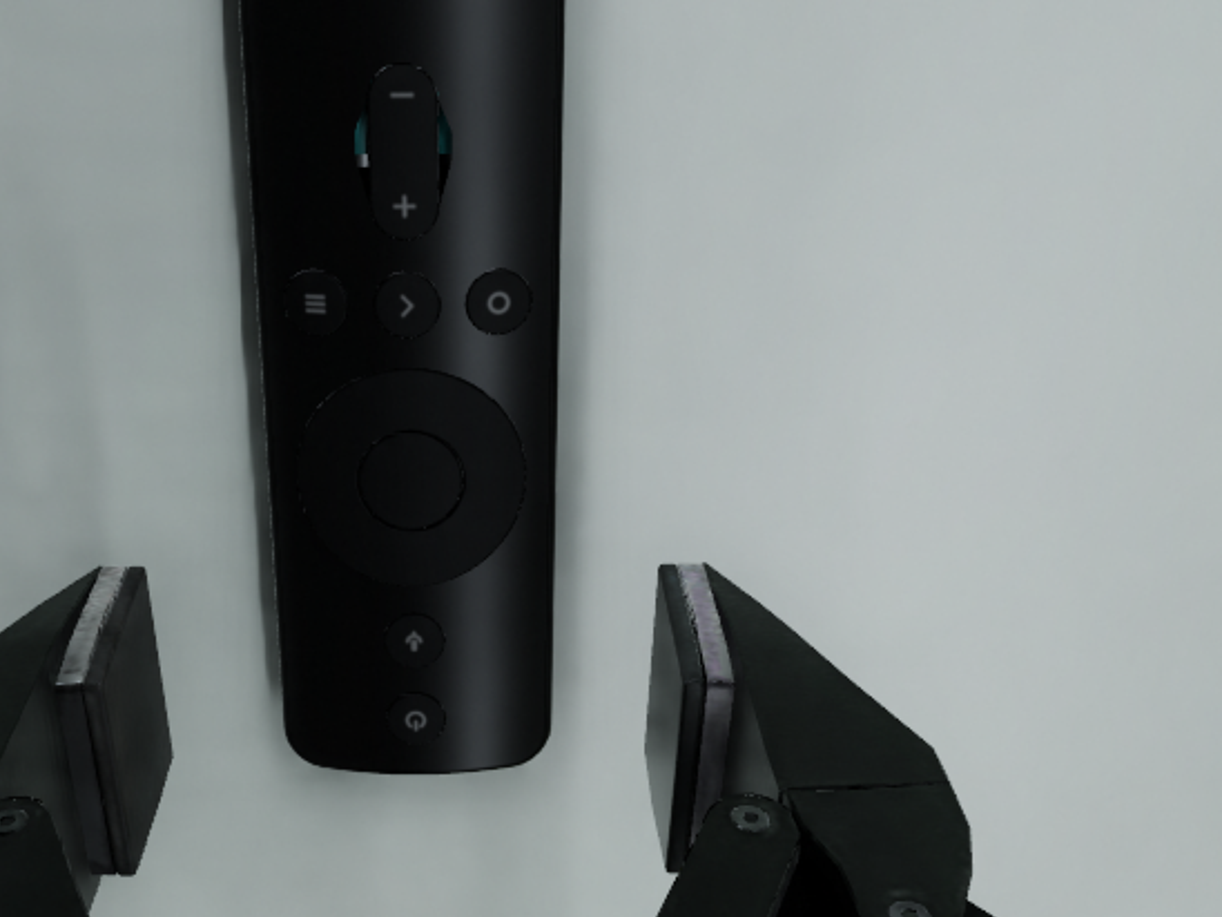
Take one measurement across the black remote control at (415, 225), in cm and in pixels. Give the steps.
Actual size ≈ 3.7 cm
Edge pixels: (252, 225), (561, 225)
Apparent size = 561 − 252 = 309 px
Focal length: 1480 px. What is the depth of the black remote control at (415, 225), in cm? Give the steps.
Depth = focal length × actual size / apparent size = 1480 × 3.7 / 309 = 17.7 cm
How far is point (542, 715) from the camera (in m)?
0.200
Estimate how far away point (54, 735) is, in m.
0.148
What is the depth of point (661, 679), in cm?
16.0
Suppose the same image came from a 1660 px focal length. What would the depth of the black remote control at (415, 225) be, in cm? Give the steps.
Depth = focal length × actual size / apparent size = 1660 × 3.7 / 309 = 19.9 cm
